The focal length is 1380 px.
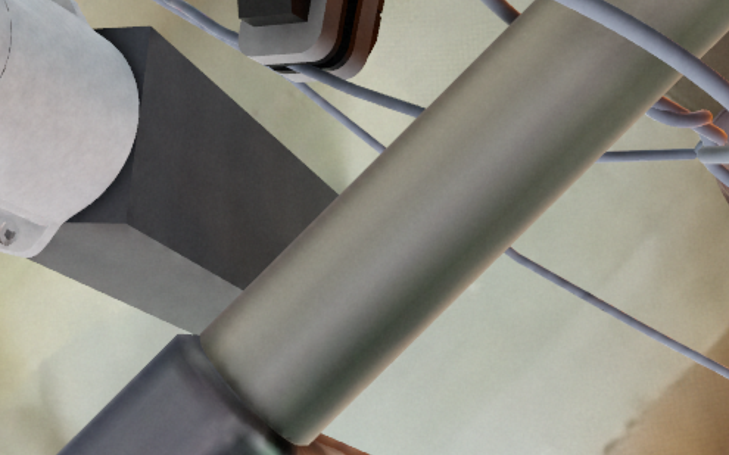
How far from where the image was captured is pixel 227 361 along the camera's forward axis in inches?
7.07

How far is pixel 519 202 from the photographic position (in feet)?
0.59

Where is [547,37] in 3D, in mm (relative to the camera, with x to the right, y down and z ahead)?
(23, -24, 178)

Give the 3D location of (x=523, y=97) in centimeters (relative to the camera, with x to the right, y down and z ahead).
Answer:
(2.0, -1.7, 17.7)

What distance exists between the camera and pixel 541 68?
0.582 ft

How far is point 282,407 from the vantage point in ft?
0.59

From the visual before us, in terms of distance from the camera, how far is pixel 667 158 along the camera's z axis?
244 mm

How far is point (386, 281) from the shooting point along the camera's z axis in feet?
0.58

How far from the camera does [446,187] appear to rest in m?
0.18

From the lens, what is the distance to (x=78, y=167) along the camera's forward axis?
87.8 centimetres
